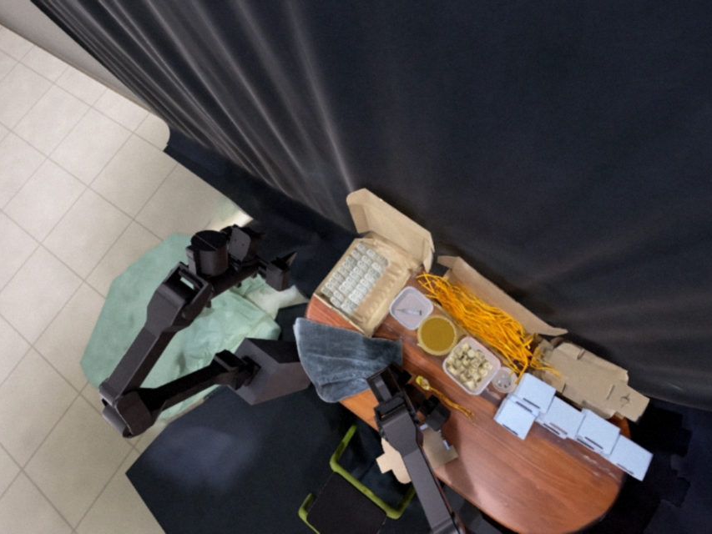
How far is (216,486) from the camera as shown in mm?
1416

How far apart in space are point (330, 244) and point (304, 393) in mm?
680

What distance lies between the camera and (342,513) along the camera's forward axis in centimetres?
105.0

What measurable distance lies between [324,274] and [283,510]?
978mm

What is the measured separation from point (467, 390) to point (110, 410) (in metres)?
0.739

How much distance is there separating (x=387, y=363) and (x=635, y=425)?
0.866 meters

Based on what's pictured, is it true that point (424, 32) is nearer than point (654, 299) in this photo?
Yes

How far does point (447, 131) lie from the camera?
45.8 centimetres

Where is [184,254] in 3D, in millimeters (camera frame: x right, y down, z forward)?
(-868, -60, 1727)

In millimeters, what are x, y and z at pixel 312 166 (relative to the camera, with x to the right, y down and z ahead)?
(-132, -310, 1033)

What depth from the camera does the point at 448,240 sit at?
0.866m

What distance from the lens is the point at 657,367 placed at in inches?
29.76

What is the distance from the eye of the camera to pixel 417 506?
125.8cm

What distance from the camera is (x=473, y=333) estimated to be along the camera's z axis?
86.3 cm

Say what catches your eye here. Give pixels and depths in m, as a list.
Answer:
- stool (356, 516): 1.040 m
- grey towel (330, 369): 0.924 m

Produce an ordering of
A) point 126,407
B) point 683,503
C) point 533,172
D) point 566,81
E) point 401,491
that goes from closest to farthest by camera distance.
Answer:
point 566,81 < point 533,172 < point 126,407 < point 683,503 < point 401,491

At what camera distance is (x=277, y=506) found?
53.35 inches

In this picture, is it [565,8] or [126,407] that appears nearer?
[565,8]
